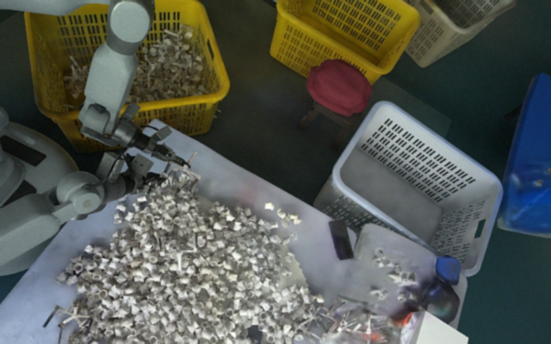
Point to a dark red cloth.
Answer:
(354, 88)

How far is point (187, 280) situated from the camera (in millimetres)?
1122

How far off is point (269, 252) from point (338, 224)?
32.1 centimetres

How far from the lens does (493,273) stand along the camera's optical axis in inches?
79.15

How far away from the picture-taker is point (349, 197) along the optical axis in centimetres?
158.5

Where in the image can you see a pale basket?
[355,179]

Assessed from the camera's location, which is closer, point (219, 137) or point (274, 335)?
point (274, 335)

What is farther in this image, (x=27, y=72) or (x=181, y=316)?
(x=27, y=72)

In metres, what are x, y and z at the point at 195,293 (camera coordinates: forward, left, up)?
(1.105, 0.242, -0.370)

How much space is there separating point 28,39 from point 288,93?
1.27 m

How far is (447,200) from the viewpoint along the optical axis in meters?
2.03

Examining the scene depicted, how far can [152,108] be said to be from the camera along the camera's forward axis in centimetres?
146.9

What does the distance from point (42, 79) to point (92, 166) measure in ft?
1.43

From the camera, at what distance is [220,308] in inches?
42.81

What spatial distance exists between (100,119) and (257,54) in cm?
139.4

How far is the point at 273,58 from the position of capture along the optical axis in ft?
7.33

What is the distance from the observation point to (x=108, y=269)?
3.675 feet

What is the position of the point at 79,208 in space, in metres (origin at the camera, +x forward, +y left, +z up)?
(0.798, 0.429, -0.080)

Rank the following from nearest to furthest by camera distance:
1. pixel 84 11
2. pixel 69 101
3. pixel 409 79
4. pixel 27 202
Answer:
1. pixel 27 202
2. pixel 84 11
3. pixel 69 101
4. pixel 409 79

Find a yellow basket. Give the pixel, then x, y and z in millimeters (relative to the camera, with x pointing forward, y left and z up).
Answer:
(298, 49), at (2061, -129, 694)
